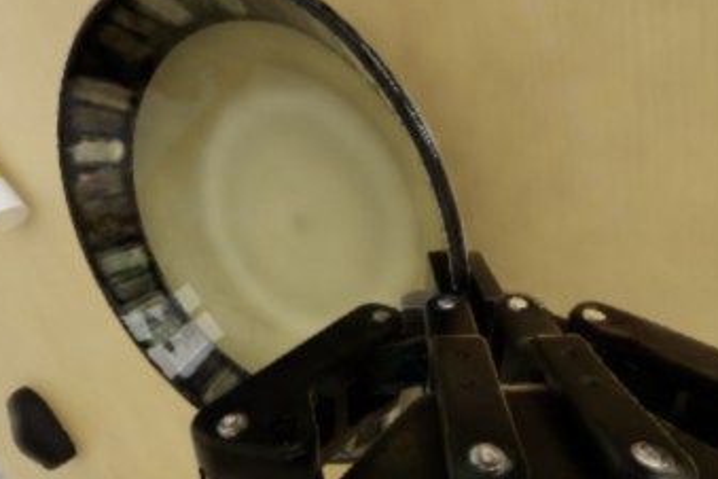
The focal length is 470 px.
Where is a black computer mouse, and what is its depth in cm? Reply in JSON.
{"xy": [30, 437], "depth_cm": 47.5}
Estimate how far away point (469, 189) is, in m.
0.192
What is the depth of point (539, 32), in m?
0.160
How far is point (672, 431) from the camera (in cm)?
8.7
